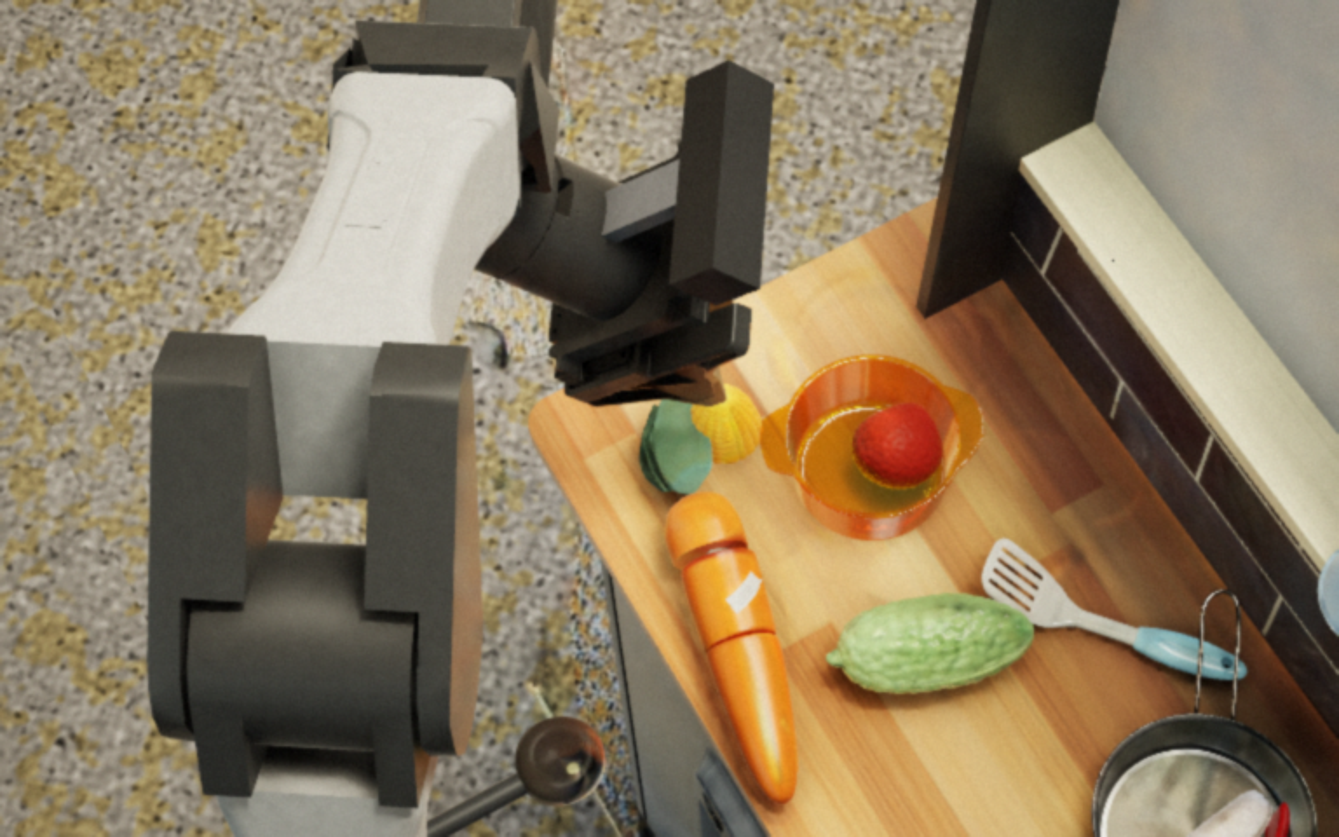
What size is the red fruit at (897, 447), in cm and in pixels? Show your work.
True size ~ 4.2 cm
Edges: (857, 468), (937, 428)
Size in the image = sqrt((937 - 857)**2 + (468 - 428)**2) = 89 px
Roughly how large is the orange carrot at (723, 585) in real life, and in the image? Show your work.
True size ~ 4.0 cm
Edges: (714, 553), (738, 636)
Size in the image = sqrt((738 - 714)**2 + (636 - 553)**2) = 86 px
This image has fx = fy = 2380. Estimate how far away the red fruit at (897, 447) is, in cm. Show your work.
Distance = focal length * true size / size in the image = 2380 * 4.2 / 89 = 112.3 cm
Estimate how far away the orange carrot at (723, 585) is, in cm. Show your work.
Distance = focal length * true size / size in the image = 2380 * 4.0 / 86 = 110.7 cm
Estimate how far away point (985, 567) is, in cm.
108.7
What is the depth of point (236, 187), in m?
1.851
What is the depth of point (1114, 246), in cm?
105.9
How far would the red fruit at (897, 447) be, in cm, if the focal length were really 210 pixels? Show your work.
Distance = focal length * true size / size in the image = 210 * 4.2 / 89 = 9.9 cm
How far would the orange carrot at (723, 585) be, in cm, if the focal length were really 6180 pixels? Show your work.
Distance = focal length * true size / size in the image = 6180 * 4.0 / 86 = 287.4 cm
